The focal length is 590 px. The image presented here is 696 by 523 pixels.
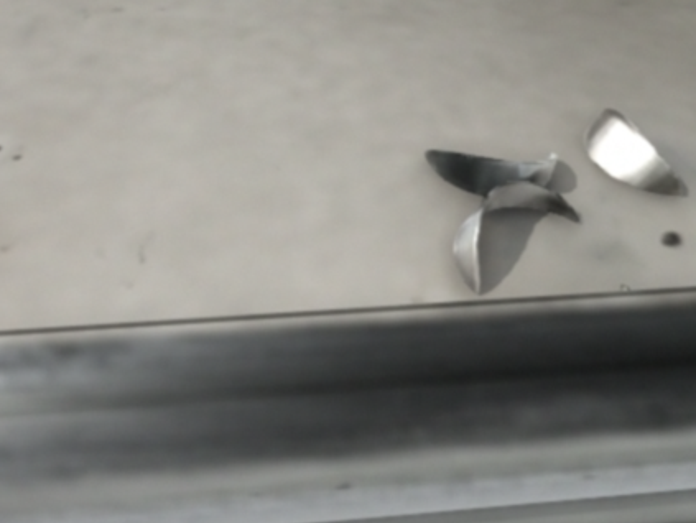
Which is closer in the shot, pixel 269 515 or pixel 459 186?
pixel 269 515

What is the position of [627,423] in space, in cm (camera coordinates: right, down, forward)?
(6.2, 3.6, 13.4)

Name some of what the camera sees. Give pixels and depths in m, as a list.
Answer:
- dark grey curved offcut [476, 180]: 0.247 m

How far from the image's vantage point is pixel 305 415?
126 mm

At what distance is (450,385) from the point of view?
5.18 inches

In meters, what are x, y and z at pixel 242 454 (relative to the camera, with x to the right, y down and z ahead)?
(-0.022, 0.041, 0.124)

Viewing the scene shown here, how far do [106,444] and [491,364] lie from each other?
8.5cm

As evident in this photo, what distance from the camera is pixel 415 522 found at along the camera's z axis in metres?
0.122

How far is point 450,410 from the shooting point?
130 mm

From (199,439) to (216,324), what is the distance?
0.095 feet

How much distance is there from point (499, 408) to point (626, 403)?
0.029 meters

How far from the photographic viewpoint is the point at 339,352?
0.134 metres

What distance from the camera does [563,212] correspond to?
0.802 ft

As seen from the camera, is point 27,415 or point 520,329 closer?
point 27,415

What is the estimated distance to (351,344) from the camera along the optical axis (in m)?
0.136

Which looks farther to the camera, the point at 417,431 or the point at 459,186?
the point at 459,186

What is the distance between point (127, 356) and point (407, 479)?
6.8 cm

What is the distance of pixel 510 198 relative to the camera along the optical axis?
0.242 metres
